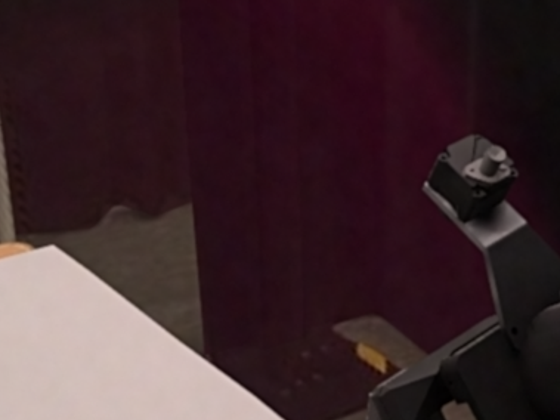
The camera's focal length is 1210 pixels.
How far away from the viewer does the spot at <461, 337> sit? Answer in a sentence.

The z-distance from the camera to the spot at <461, 337> is 51.2 centimeters.

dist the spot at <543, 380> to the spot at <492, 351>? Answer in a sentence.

The actual distance between the spot at <543, 380> and the spot at <492, 351> is close to 2.3 centimeters.

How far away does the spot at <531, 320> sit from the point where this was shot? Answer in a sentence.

From where the picture was taken, the spot at <531, 320> is about 49.5 centimeters away.

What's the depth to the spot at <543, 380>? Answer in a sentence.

Measured from the camera, the spot at <543, 380> is 47.7 centimeters away.

